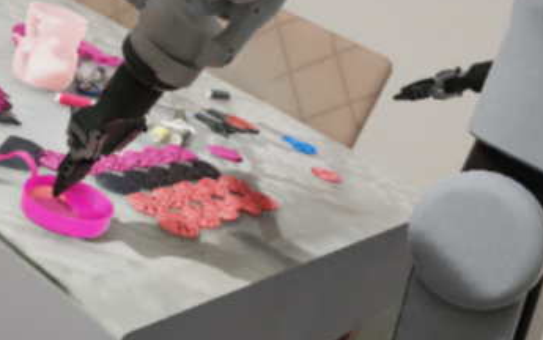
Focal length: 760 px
For the log: distance between the pink jar at <57, 44> and the magenta container at <88, 225>?
Options: 448 mm | 1726 mm | 879 mm | 228 mm
Answer:
448 mm
For the log: distance between the spot at pixel <132, 62> and the spot at pixel <461, 181>?
Options: 534 mm | 233 mm | 353 mm | 154 mm
Answer:
353 mm
For the log: distance between the spot at pixel <337, 79> and the spot at pixel <121, 90>?
Options: 902 mm | 1620 mm
Answer:
902 mm
For the log: distance between the spot at pixel <71, 233> and the spot at pixel <353, 71>?
Options: 1713 mm | 3237 mm | 907 mm
Answer:
907 mm
Relative to the camera, is the pink jar at <57, 44> farther off than the spot at pixel <121, 90>?
Options: No | Yes
Answer:
Yes
Say the depth of the magenta container at <88, 225>.
Options: 765 mm | 1600 mm
Answer:
765 mm
Could you estimate how far the spot at pixel <71, 233> is from the camera?
Options: 1088 mm | 760 mm | 1559 mm
Answer:
760 mm
What is the distance between the camera and the spot at pixel <132, 62>?
Options: 444 mm | 288 mm | 686 mm | 187 mm
Answer:
686 mm
